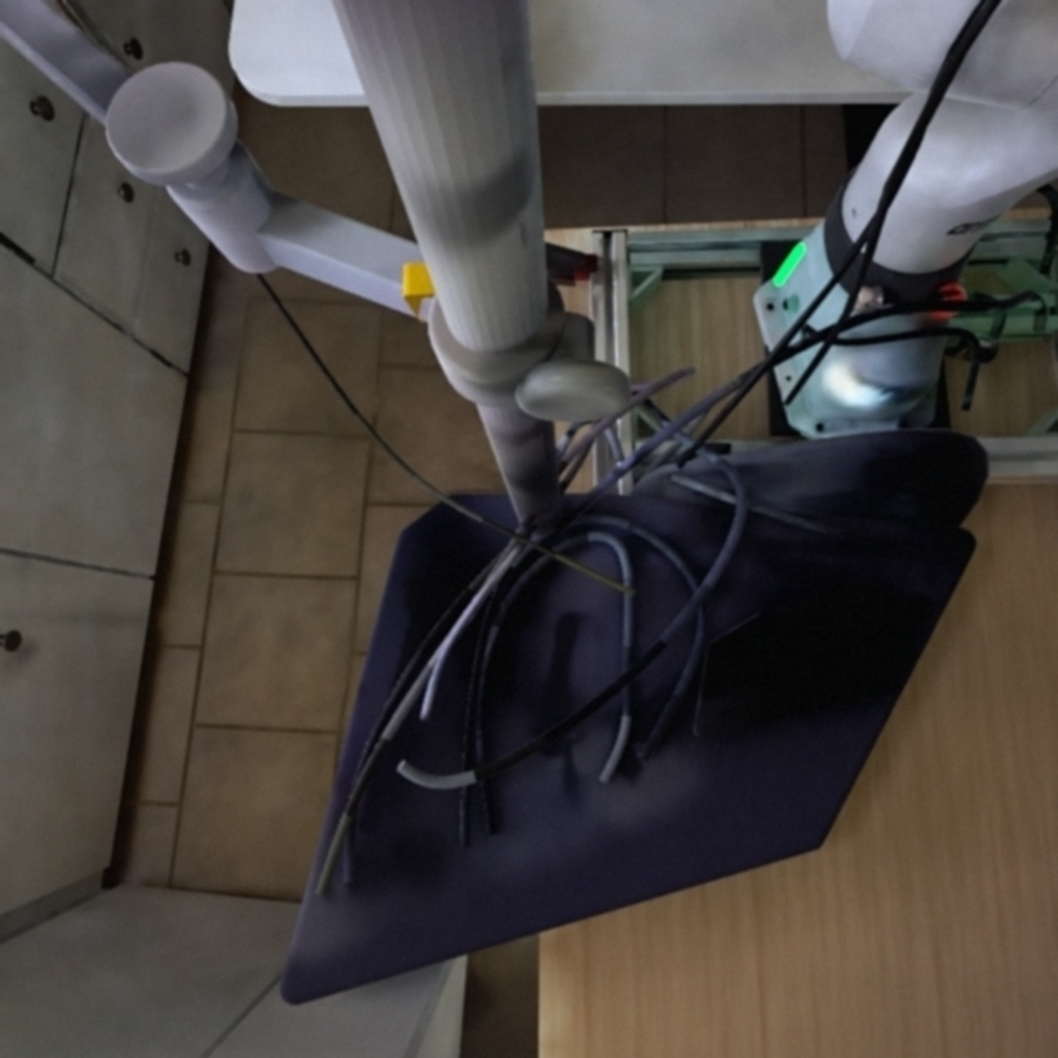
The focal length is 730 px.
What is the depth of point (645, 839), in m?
0.604
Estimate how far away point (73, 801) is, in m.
1.277
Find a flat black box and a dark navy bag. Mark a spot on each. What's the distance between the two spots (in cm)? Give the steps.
Flat black box: at (747, 672), depth ≈ 60.1 cm
Dark navy bag: at (942, 466), depth ≈ 65.0 cm
Offset in the image plane ≈ 25.9 cm
Depth offset = 65.0 − 60.1 = 4.9 cm
Distance = √(offset in the image plane² + depth offset²) = √(25.9² + 4.9²) = 26.4 cm
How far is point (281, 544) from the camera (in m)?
1.550
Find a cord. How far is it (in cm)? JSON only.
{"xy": [621, 683], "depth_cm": 57.7}
